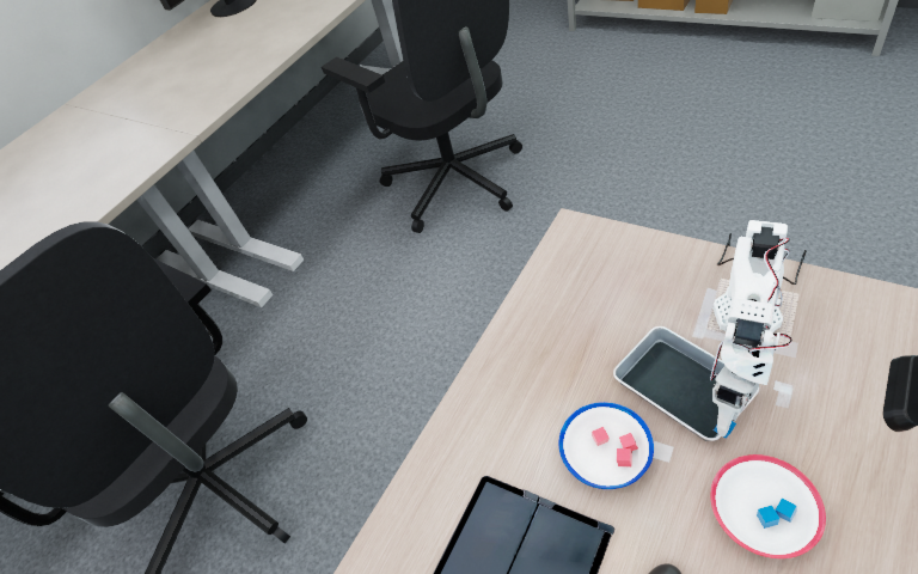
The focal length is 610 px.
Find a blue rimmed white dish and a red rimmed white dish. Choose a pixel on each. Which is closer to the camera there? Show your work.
Blue rimmed white dish: pixel (581, 458), depth: about 95.7 cm
Red rimmed white dish: pixel (735, 505), depth: about 86.9 cm
Comparison: 86.9 < 95.7
Closer: red rimmed white dish
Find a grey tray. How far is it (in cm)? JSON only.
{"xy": [620, 371], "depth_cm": 103.5}
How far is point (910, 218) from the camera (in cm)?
203.8
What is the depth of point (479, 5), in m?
1.941
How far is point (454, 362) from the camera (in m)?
2.032
